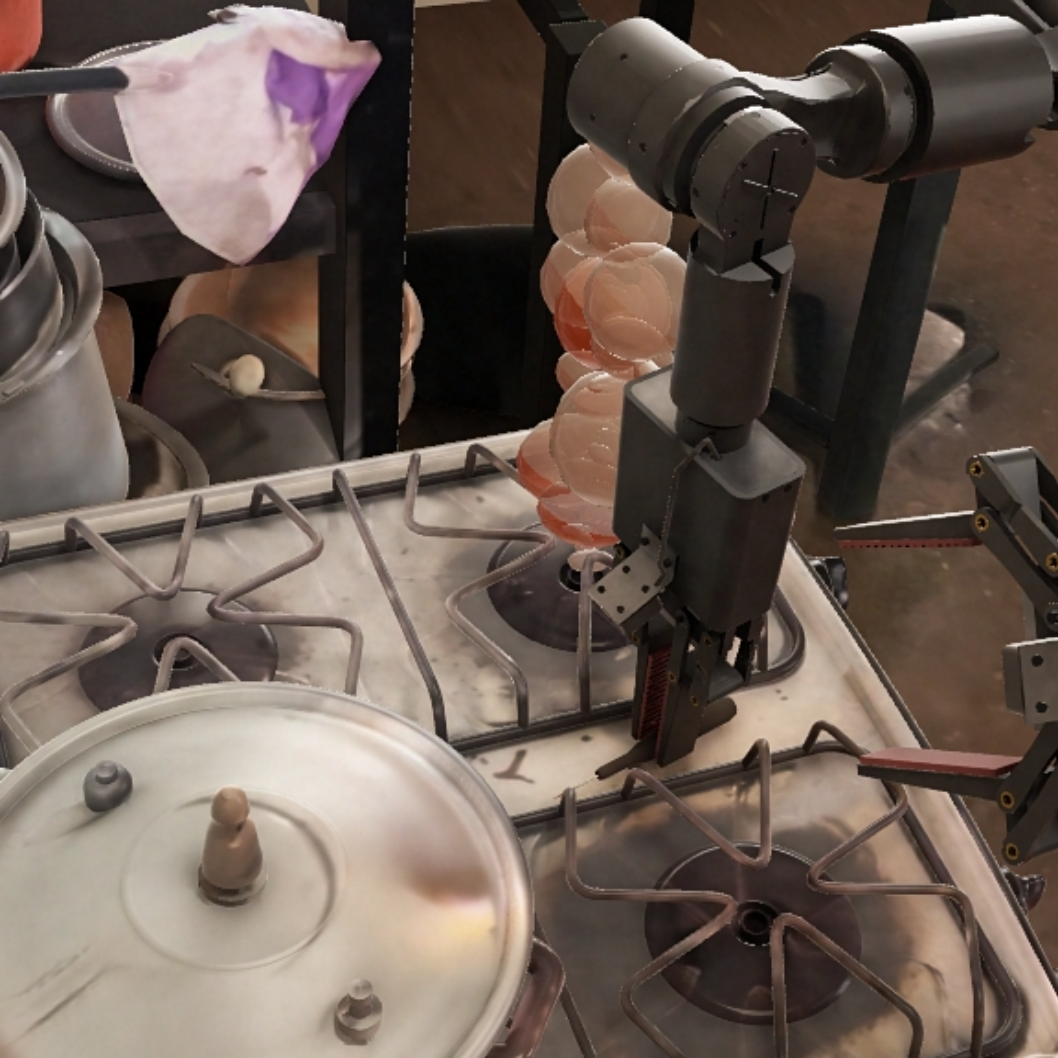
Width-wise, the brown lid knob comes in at 2.2 cm.
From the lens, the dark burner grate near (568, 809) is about 102.0 cm away.
